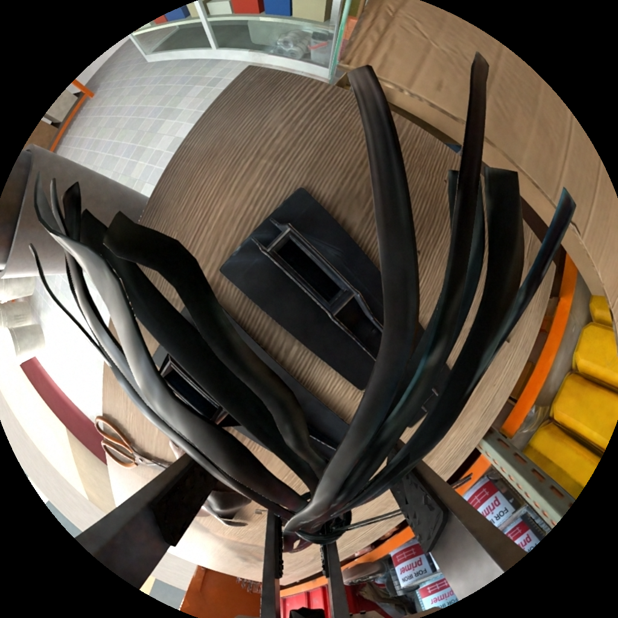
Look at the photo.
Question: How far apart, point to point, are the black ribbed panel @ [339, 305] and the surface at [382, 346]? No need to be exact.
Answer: Approximately 5 inches.

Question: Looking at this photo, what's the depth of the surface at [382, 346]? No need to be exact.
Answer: Approximately 1 inch.

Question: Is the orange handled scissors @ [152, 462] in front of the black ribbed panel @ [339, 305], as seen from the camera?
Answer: No.

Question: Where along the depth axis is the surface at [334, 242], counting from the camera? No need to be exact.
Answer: Approximately 8 inches.

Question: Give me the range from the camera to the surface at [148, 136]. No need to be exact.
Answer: Approximately 32 inches.

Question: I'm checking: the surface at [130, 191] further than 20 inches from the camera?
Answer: No.

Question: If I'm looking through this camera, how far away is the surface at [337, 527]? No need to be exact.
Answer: Approximately 3 inches.

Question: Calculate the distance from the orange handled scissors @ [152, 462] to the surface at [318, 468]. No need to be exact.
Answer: Approximately 14 inches.

